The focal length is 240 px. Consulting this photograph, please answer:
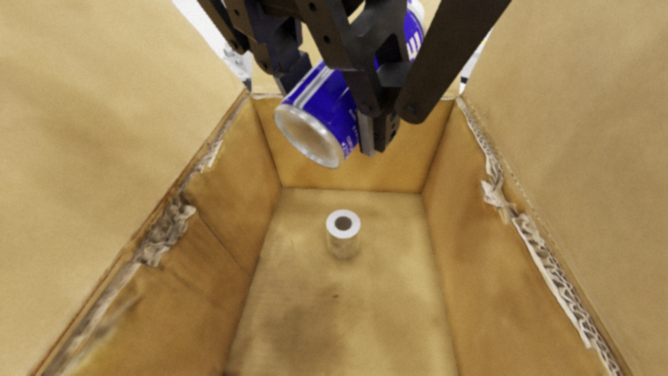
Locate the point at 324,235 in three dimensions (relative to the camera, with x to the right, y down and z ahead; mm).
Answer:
(-12, 62, 313)

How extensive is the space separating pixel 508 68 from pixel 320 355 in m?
0.29

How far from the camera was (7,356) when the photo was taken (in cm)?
9.1

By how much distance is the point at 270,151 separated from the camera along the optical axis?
12.62 inches

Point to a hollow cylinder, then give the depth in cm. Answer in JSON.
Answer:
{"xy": [346, 231], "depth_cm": 25.8}

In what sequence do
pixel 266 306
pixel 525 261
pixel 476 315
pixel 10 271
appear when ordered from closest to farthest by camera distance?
pixel 10 271
pixel 525 261
pixel 476 315
pixel 266 306

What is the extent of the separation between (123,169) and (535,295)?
0.800 ft

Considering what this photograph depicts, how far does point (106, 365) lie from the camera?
0.12 metres

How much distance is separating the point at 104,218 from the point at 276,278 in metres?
0.18

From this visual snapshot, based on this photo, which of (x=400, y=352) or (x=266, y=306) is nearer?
(x=400, y=352)

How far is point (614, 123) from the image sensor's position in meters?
0.11

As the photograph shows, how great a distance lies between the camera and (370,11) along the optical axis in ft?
0.27

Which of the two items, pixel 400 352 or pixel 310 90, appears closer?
pixel 310 90

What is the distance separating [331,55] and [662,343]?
0.15 meters

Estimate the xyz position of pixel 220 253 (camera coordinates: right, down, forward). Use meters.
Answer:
(-0.100, 0.058, 0.211)

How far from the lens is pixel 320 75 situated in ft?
0.37

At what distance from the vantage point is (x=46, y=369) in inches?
3.88

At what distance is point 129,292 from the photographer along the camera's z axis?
0.417 ft
